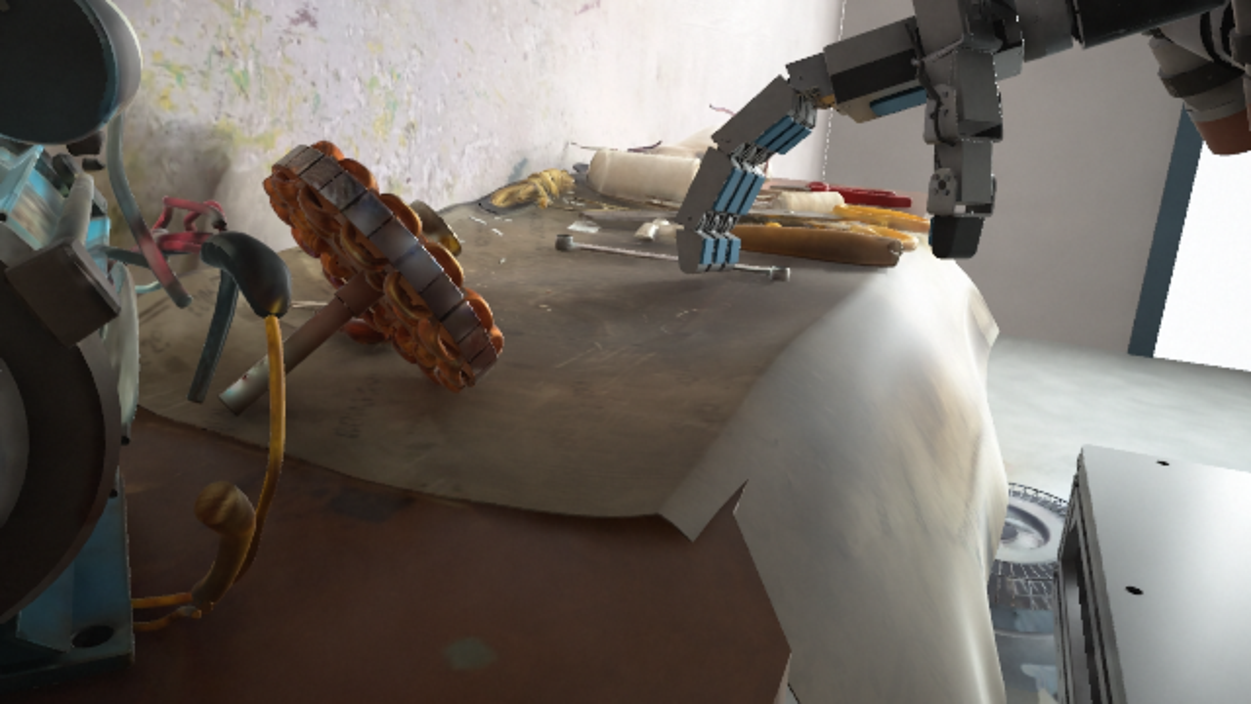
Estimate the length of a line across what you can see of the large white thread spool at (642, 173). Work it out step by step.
Actual size ≈ 5.3 cm
Endpoints: (639, 205), (644, 154)
Size in pixels = √((644 − 639)² + (205 − 154)²) = 51 px
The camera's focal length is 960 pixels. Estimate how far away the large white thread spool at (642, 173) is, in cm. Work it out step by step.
Distance = focal length × actual size ÷ size in pixels = 960 × 5.3 ÷ 51 = 99.8 cm
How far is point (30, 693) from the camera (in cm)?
24.1
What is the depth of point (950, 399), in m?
0.69
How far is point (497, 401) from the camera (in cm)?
45.1
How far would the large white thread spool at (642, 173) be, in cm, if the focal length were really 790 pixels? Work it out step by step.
Distance = focal length × actual size ÷ size in pixels = 790 × 5.3 ÷ 51 = 82.1 cm
